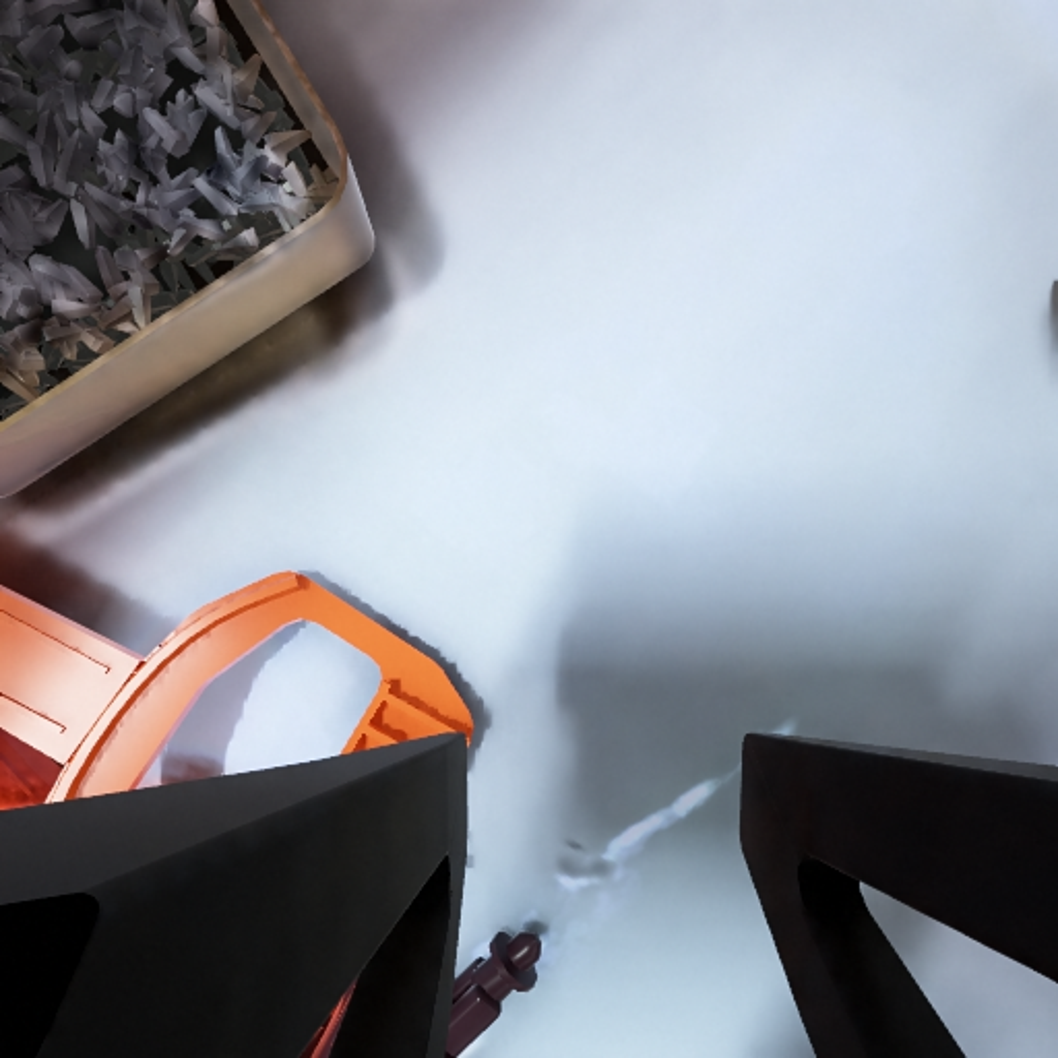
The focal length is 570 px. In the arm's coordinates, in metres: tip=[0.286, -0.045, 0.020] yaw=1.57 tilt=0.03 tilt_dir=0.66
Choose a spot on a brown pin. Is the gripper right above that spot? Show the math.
Brown pin: pixel (484, 997)
Spot straight below the gripper: (570, 664)
Gap right in the image ≈ -0.017 m
Gap up in the image ≈ -0.063 m
Image right, in the arm's axes = (cos(yaw), sin(yaw)) = (cos(1.57), sin(1.57)) = (0.001, 1.000)
Image up, in the arm's axes = (-sin(yaw), cos(yaw)) = (-1.000, 0.001)
Move = gap right * image right + gap up * image up = -0.017 * (0.001, 1.000) + (-0.063) * (-1.000, 0.001) = (0.063, -0.017) m
Goal = tip + move = (0.286, -0.045) + (0.063, -0.017) = (0.349, -0.062) m
Length of the move = sqrt(0.063^2 + (-0.017)^2) = 0.065 m
Lined up (within 0.02 m)? 0.065 >= 0.02, so no
